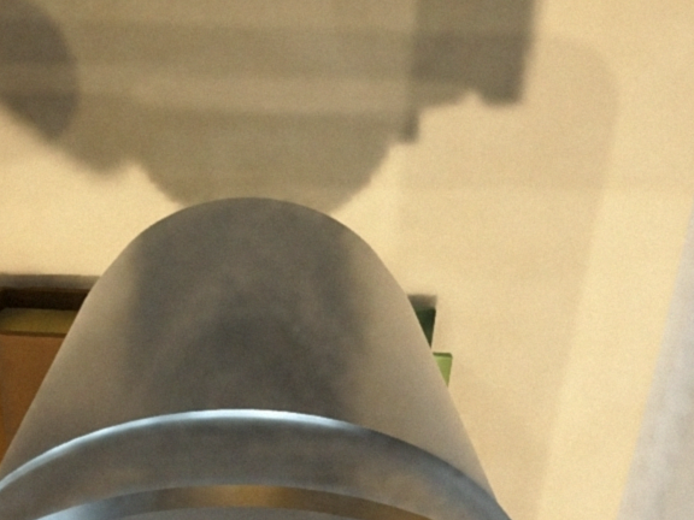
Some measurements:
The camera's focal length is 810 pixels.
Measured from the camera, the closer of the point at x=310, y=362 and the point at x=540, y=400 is the point at x=310, y=362.
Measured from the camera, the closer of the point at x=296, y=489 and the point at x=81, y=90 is the point at x=296, y=489.
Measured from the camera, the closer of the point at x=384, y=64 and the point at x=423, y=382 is the point at x=423, y=382.
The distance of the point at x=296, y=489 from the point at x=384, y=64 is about 0.180 m.
